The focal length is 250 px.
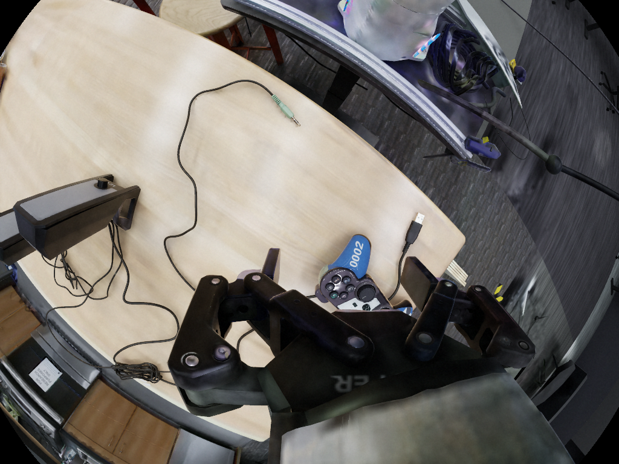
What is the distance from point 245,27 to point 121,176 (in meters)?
1.302

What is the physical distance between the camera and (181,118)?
0.260m

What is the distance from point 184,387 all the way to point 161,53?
1.255ft

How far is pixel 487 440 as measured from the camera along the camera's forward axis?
0.064 ft

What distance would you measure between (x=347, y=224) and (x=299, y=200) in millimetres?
67

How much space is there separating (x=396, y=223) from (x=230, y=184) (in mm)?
218

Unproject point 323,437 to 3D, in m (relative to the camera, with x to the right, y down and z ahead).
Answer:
(0.002, 0.037, 0.033)

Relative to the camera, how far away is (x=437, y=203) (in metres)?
1.311

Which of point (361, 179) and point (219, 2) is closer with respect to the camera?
point (361, 179)

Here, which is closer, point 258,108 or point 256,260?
point 258,108

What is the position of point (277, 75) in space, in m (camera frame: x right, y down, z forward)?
(-0.166, -0.821, 1.095)

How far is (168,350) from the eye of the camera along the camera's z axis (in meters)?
0.334

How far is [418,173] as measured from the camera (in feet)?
4.143

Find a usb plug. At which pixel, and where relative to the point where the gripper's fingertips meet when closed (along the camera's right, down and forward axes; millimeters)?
(411,234), offset (114, -14, 136)

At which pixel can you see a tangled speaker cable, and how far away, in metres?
[152,367], 0.329 metres

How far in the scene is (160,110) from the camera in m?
0.253

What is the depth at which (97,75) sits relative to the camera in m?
0.223

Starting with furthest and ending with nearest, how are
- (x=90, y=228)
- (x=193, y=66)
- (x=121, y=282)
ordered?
(x=121, y=282), (x=193, y=66), (x=90, y=228)

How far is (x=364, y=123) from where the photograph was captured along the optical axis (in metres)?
1.184
